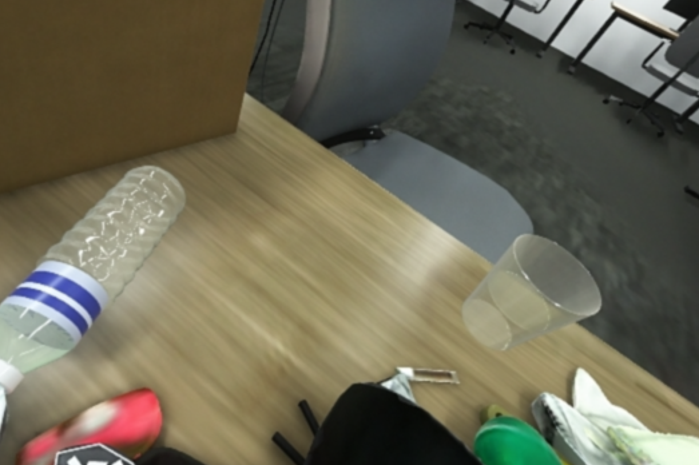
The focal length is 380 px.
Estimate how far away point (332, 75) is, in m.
0.623
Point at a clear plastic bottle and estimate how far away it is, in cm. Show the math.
Location: (92, 270)
Edge pixels: (2, 360), (173, 177)
Size in pixels = sqrt((173 - 2)**2 + (360 - 177)**2) = 250 px
True size ~ 17.5 cm
Distance from the camera = focal length * true size / size in pixels = 380 * 17.5 / 250 = 26.6 cm
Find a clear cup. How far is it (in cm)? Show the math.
Location: (540, 274)
Edge pixels: (486, 345), (574, 257)
Size in pixels = sqrt((574 - 486)**2 + (345 - 257)**2) = 124 px
True size ~ 12.5 cm
Distance from the camera = focal length * true size / size in pixels = 380 * 12.5 / 124 = 38.3 cm
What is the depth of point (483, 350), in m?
0.397
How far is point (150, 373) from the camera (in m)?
0.282
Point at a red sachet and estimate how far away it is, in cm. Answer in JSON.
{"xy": [108, 420], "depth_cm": 24.8}
